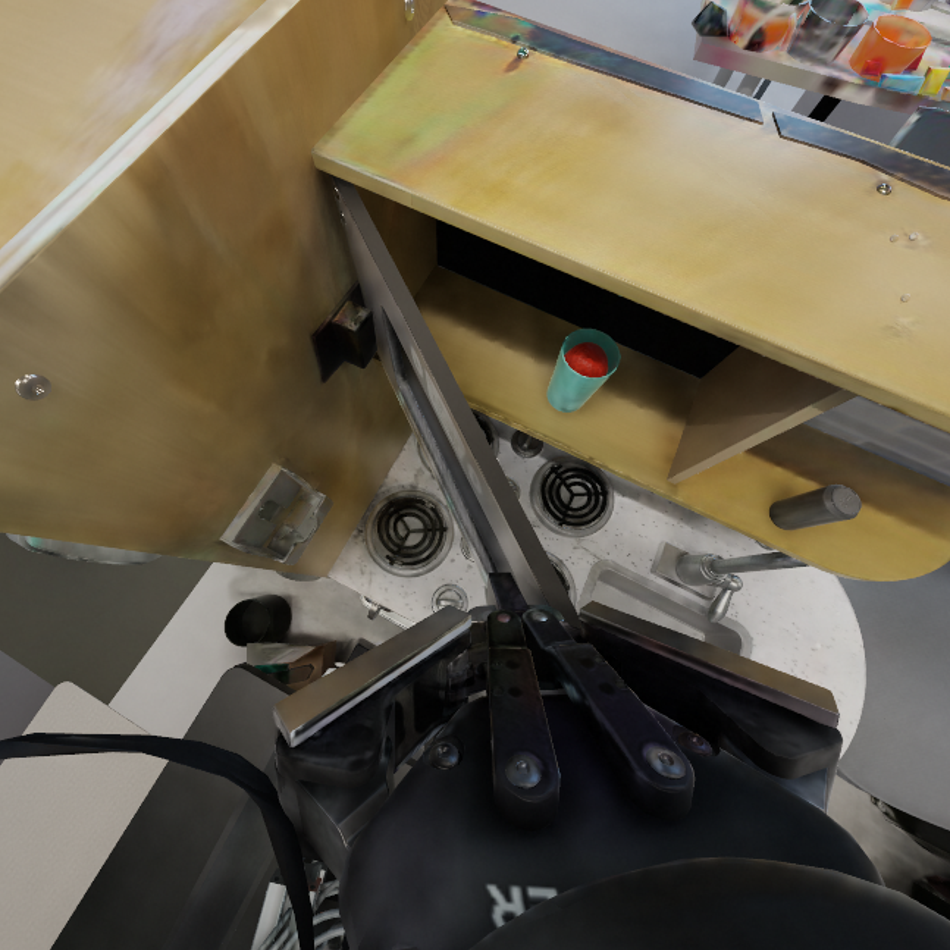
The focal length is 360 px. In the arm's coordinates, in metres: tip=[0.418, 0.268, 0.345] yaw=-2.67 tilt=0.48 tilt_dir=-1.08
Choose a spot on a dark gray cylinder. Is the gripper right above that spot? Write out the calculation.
Dark gray cylinder: at (825, 511)
Where the gripper would land: (460, 593)
Offset right in the image ≈ 0.272 m
Offset up in the image ≈ 0.056 m
Image right, in the arm's axes = (cos(yaw), sin(yaw)) = (cos(-2.67), sin(-2.67)) = (-0.891, -0.454)
Image up, in the arm's axes = (-sin(yaw), cos(yaw)) = (0.454, -0.891)
Move = offset right · image right + offset up · image up = 0.272 · (-0.891, -0.454) + 0.056 · (0.454, -0.891) = (-0.217, -0.173) m
New position = tip + move = (0.418, 0.268) + (-0.217, -0.173) = (0.201, 0.095) m
Length of the move = √((-0.217)² + (-0.173)²) = 0.278 m
Lined up (within 0.02 m)? 0.278 ≥ 0.02, so no
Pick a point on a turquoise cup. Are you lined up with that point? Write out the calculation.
Turquoise cup: at (563, 400)
Where the gripper would land: (460, 593)
Offset right in the image ≈ 0.085 m
Offset up in the image ≈ 0.168 m
Image right, in the arm's axes = (cos(yaw), sin(yaw)) = (cos(-2.67), sin(-2.67)) = (-0.891, -0.454)
Image up, in the arm's axes = (-sin(yaw), cos(yaw)) = (0.454, -0.891)
Move = offset right · image right + offset up · image up = 0.085 · (-0.891, -0.454) + 0.168 · (0.454, -0.891) = (0.001, -0.188) m
New position = tip + move = (0.418, 0.268) + (0.001, -0.188) = (0.419, 0.080) m
Length of the move = √(0.001² + (-0.188)²) = 0.188 m
Lined up (within 0.02 m)? 0.188 ≥ 0.02, so no
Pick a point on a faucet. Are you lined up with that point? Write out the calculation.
Faucet: at (781, 558)
Where the gripper would land: (460, 593)
Offset right in the image ≈ 0.342 m
Offset up in the image ≈ 0.032 m
Image right, in the arm's axes = (cos(yaw), sin(yaw)) = (cos(-2.67), sin(-2.67)) = (-0.891, -0.454)
Image up, in the arm's axes = (-sin(yaw), cos(yaw)) = (0.454, -0.891)
Move = offset right · image right + offset up · image up = 0.342 · (-0.891, -0.454) + 0.032 · (0.454, -0.891) = (-0.290, -0.184) m
New position = tip + move = (0.418, 0.268) + (-0.290, -0.184) = (0.128, 0.084) m
Length of the move = √((-0.290)² + (-0.184)²) = 0.343 m
Lined up (within 0.02 m)? 0.343 ≥ 0.02, so no
